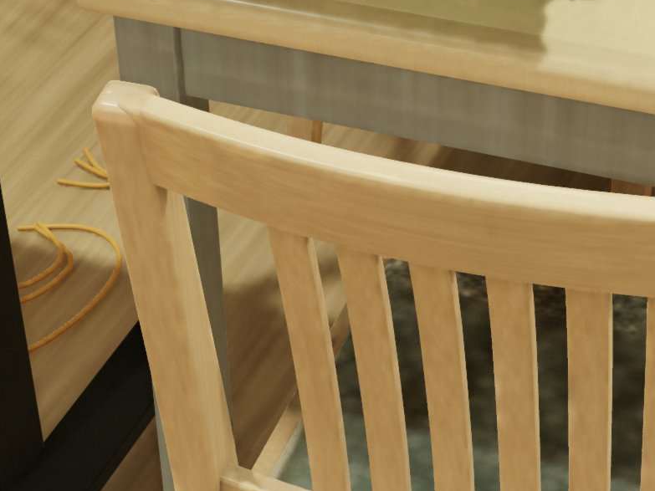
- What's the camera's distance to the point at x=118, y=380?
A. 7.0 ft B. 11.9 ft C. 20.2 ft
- A. 7.0 ft
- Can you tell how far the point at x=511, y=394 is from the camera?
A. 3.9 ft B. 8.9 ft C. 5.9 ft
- A. 3.9 ft
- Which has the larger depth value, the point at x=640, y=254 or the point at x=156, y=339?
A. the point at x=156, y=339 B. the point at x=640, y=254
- A. the point at x=156, y=339
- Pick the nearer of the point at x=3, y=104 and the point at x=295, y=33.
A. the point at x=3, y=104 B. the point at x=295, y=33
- B. the point at x=295, y=33
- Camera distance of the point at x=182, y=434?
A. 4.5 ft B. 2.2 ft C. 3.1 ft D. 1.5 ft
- A. 4.5 ft
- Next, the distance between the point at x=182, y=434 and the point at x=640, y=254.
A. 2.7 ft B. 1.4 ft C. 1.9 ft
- B. 1.4 ft
